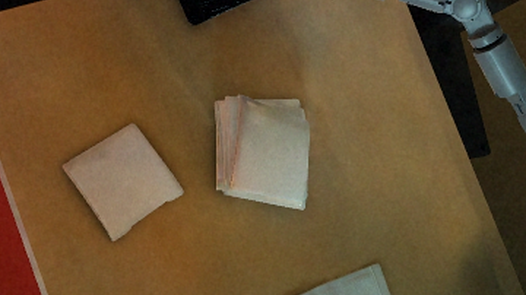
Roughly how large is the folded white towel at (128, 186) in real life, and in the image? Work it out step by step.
Physical span ≈ 14.1 cm
Edge pixels: (98, 143), (147, 214)
Span in the image = √((147 − 98)² + (214 − 143)²) = 86 px
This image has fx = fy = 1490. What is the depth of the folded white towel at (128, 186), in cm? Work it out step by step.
Depth = focal length × physical span ÷ span in the image = 1490 × 14.1 ÷ 86 = 244.3 cm
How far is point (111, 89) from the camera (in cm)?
248.0
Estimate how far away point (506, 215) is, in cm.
366.9
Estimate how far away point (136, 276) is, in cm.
239.8
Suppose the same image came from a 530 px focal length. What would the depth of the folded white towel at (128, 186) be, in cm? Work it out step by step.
Depth = focal length × physical span ÷ span in the image = 530 × 14.1 ÷ 86 = 86.9 cm
